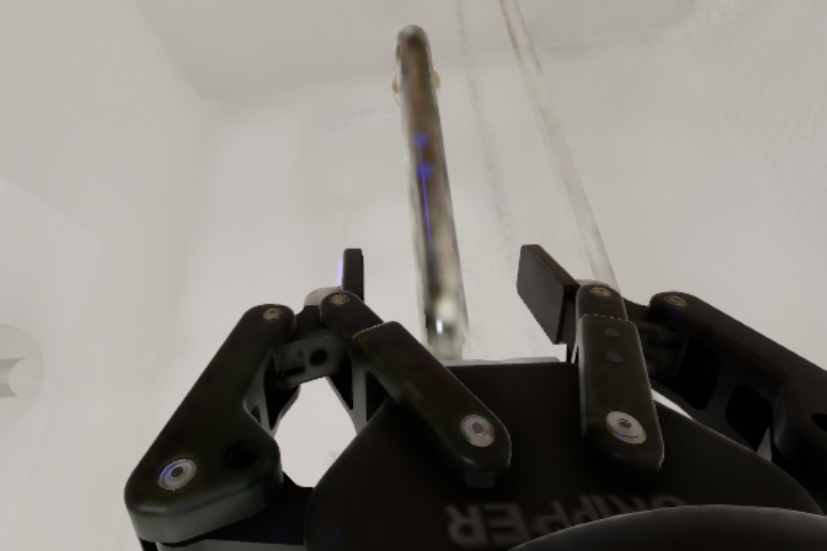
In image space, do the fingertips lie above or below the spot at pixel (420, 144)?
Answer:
below
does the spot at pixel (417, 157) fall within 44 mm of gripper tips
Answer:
nope
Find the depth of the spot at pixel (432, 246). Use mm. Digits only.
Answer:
180
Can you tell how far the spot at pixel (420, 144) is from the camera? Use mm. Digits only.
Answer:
203
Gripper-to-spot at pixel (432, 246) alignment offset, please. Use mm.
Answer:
left 0, then up 2
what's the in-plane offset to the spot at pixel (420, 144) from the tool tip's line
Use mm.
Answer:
left 1, then up 40
